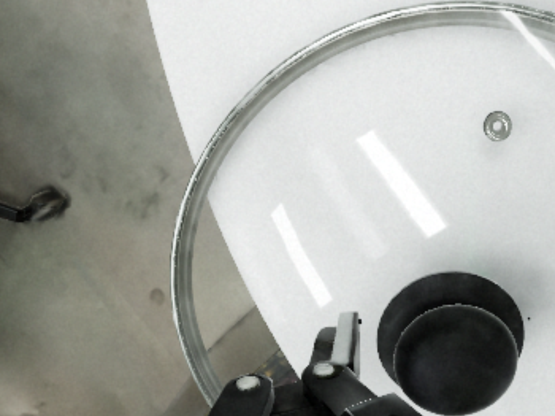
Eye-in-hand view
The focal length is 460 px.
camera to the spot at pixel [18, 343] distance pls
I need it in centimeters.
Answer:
roughly 111.8 centimeters
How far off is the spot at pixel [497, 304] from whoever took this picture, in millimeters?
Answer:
roughly 160 millimeters
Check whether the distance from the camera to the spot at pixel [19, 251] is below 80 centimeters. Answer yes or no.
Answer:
no
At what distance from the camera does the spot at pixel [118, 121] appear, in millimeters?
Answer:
roughly 972 millimeters
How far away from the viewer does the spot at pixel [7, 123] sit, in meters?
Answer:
roughly 1.018 meters
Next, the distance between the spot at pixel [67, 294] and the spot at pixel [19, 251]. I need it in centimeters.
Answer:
roughly 12.2 centimeters
